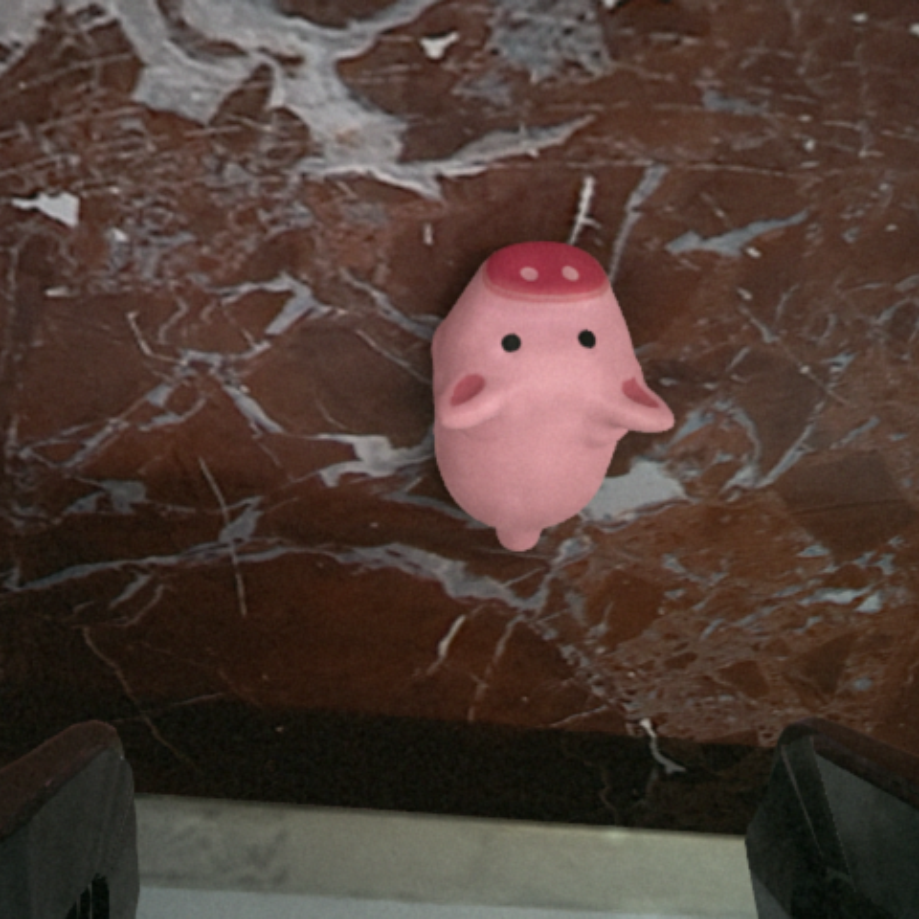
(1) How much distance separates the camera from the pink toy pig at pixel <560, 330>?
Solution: 16.8 centimeters.
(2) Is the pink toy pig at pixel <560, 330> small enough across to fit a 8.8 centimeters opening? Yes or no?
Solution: Yes.
